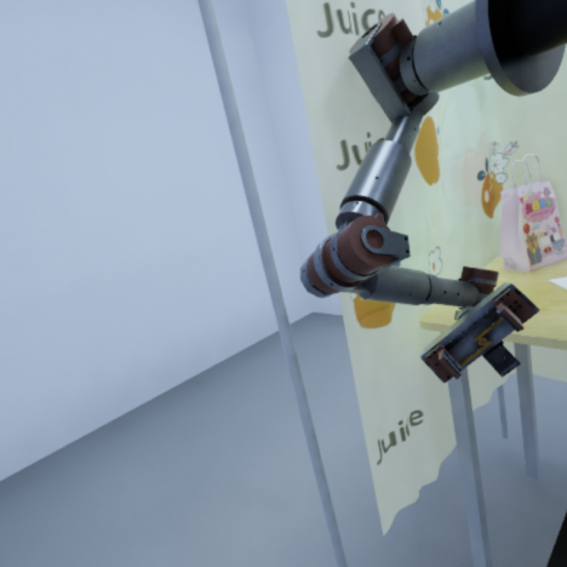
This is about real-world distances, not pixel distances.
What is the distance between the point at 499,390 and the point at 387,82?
1235mm

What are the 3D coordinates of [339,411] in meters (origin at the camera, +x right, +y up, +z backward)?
(0.278, -0.623, -1.846)

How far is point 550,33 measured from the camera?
0.414 metres

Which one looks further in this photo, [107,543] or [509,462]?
[107,543]

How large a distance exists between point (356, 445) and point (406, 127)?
135.7cm

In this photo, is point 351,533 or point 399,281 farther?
point 351,533

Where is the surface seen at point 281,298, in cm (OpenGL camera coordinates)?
(-0.2, -2.6, -66.4)

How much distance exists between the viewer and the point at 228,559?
4.007 feet

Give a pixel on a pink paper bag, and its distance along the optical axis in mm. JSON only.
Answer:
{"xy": [543, 245], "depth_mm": 965}

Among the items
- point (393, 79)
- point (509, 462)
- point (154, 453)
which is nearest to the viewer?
point (393, 79)

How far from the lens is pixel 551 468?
1.249 metres

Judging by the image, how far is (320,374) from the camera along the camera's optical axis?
88.31 inches

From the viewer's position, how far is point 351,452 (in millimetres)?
1551

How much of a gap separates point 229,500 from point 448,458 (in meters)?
0.843

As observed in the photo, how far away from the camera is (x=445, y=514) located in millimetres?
1185

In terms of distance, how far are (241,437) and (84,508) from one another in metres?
0.699

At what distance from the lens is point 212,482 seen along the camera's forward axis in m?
1.578

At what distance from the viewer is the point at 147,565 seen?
127.4 centimetres
